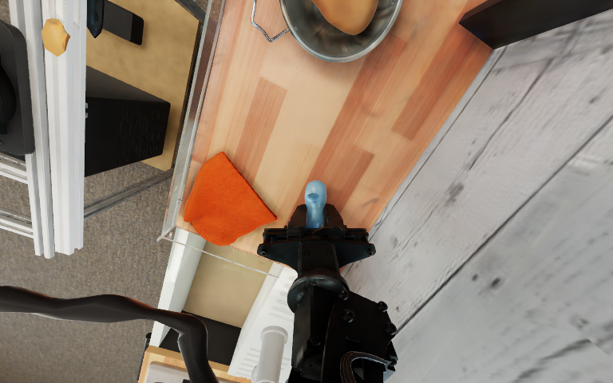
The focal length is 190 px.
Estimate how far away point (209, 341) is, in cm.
43.7
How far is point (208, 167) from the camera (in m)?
0.23
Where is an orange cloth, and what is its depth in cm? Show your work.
Pixel: (215, 209)
Edge pixels: (196, 176), (244, 235)
Size in the image = sqrt((244 - 196)^2 + (235 - 176)^2) = 76 px
Real size ≈ 9.6 cm
Distance from the camera = focal length * real size / size in the image = 190 * 9.6 / 76 = 24.0 cm
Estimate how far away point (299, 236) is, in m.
0.17
